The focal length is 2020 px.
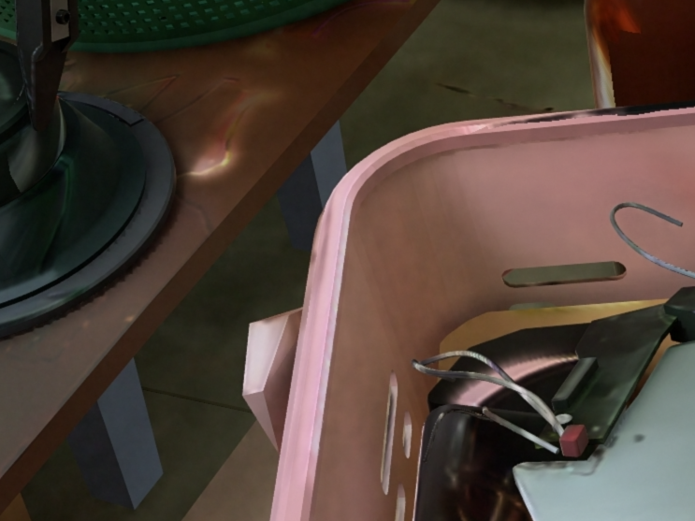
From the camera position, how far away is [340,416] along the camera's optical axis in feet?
1.920

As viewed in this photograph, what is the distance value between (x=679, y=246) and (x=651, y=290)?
20 millimetres

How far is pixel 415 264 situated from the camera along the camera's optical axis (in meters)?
0.669

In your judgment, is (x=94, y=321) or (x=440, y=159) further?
(x=94, y=321)

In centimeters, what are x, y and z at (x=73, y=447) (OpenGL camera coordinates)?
(-12.1, -8.3, -89.4)

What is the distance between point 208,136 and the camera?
31.45 inches

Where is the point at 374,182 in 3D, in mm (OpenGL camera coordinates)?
(9, 25, -645)

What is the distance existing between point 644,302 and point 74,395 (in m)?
0.196

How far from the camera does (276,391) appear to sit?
0.589 meters

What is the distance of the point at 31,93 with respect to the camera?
71.1 cm

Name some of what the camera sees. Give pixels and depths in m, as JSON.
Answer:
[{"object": "white cover", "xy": [646, 463], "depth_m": 0.528}]

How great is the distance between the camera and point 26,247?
2.403ft

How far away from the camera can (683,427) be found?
543 millimetres

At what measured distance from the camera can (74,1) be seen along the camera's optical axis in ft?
2.321

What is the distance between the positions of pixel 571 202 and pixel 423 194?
0.161ft

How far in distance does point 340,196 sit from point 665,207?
0.360 feet

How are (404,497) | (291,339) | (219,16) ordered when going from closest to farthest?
(291,339) → (404,497) → (219,16)

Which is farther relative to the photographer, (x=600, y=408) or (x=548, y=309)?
(x=548, y=309)
